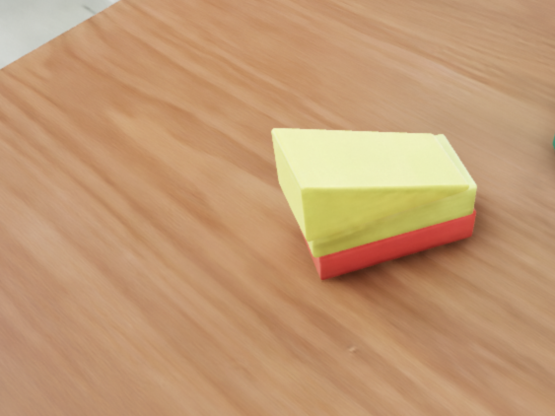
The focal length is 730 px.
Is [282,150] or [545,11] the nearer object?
[282,150]

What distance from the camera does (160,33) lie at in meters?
0.381

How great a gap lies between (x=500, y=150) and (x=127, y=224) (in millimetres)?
156

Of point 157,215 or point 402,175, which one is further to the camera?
point 157,215

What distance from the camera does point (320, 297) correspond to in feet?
0.862

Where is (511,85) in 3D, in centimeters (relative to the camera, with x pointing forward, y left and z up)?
(32.8, -10.5, 5.5)

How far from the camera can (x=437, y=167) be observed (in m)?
0.249

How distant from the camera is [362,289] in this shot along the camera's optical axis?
26.3cm

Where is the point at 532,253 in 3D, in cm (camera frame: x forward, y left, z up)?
(26.6, -9.4, -1.7)

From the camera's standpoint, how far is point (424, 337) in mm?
248

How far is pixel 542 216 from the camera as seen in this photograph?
0.909 ft

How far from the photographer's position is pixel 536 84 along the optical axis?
0.327m

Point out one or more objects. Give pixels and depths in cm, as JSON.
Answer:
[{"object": "yellow block", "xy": [348, 192], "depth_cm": 22.9}, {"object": "red block", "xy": [391, 243], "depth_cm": 26.2}]

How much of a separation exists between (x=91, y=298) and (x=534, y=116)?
198 mm

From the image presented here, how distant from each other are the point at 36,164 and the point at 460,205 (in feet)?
0.605

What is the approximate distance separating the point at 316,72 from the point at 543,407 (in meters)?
0.186

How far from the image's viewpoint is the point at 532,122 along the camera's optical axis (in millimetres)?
311

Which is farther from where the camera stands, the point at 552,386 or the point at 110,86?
the point at 110,86
